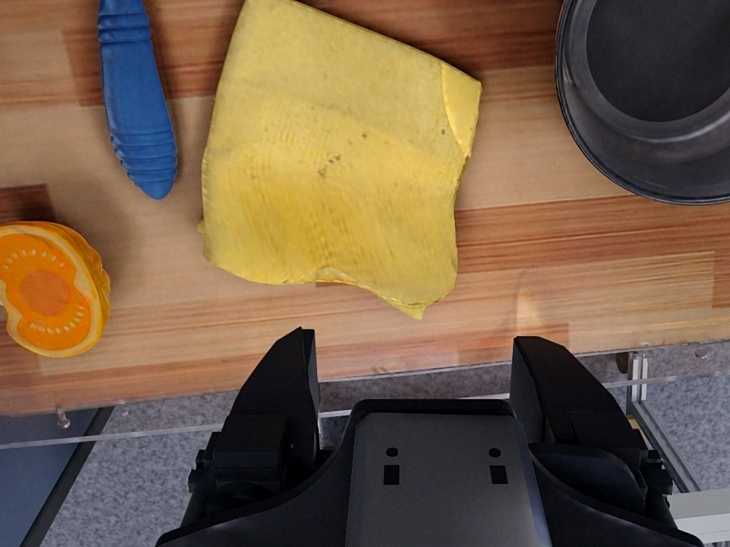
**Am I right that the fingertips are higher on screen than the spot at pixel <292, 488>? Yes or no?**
Yes.

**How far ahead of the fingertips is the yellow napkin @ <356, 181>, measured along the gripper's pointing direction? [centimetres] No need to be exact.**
13cm ahead.

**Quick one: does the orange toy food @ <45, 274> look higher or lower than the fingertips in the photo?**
The orange toy food @ <45, 274> is higher in the photo.

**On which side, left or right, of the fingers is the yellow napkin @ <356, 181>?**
Pretty sure it's left.

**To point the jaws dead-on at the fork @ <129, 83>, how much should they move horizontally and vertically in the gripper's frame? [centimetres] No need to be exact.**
Go 11cm left and 5cm up.

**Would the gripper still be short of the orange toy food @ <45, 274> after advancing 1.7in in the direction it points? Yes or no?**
Yes

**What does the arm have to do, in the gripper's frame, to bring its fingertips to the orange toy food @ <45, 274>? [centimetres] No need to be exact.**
Move 15cm left, 2cm down and 10cm forward.

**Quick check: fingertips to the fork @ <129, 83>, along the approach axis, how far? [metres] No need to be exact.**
About 0.12m, forward only.

